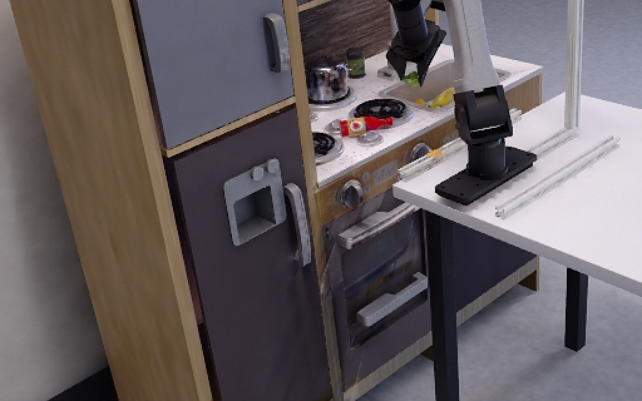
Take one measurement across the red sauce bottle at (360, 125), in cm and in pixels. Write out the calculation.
Physical size ≈ 10.6 cm
Endpoints: (339, 129), (392, 120)
Size in pixels = sqrt((392 - 339)^2 + (129 - 120)^2) = 54 px
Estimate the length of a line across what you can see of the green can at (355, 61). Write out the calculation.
Physical size ≈ 7.0 cm
Endpoints: (354, 47), (357, 78)
Size in pixels = sqrt((357 - 354)^2 + (78 - 47)^2) = 31 px
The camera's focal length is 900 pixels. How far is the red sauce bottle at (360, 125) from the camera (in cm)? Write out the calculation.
Distance = focal length * physical size / size in pixels = 900 * 10.6 / 54 = 176.7 cm
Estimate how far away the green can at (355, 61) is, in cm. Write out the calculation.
Distance = focal length * physical size / size in pixels = 900 * 7.0 / 31 = 203.2 cm
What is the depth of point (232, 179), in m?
1.481
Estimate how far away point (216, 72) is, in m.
1.399
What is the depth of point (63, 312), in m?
1.913
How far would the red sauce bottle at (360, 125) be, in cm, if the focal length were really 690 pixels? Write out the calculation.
Distance = focal length * physical size / size in pixels = 690 * 10.6 / 54 = 135.4 cm
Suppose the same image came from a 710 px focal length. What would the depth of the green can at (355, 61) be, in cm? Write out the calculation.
Distance = focal length * physical size / size in pixels = 710 * 7.0 / 31 = 160.3 cm
